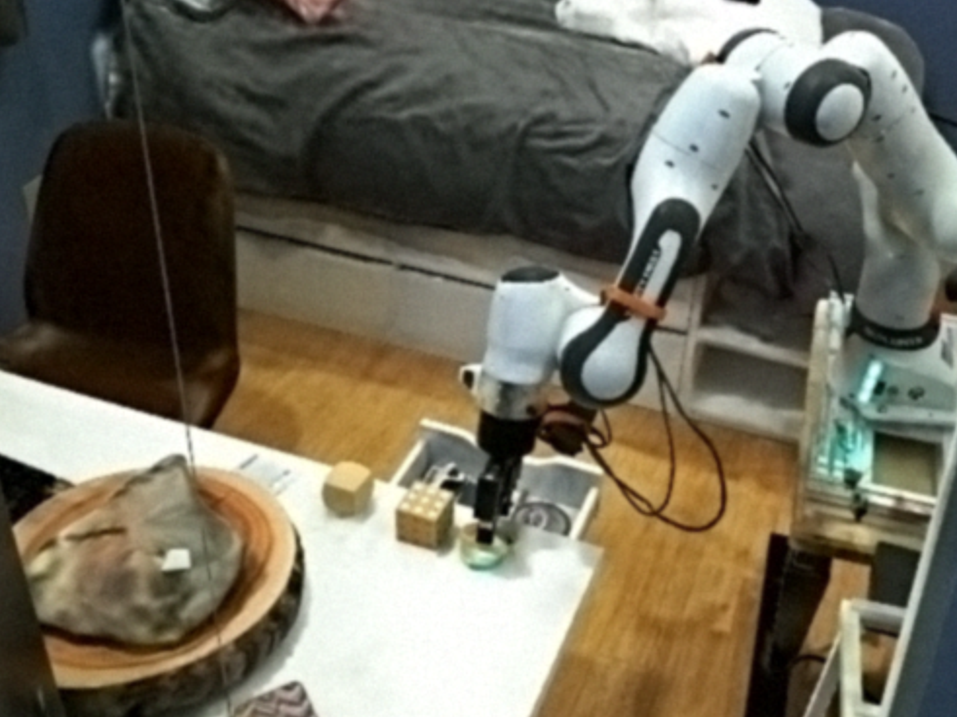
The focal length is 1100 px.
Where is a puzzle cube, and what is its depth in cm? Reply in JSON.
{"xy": [429, 525], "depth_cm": 139.1}
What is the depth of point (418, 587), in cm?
136.5
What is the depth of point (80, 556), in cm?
121.1
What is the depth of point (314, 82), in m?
2.65
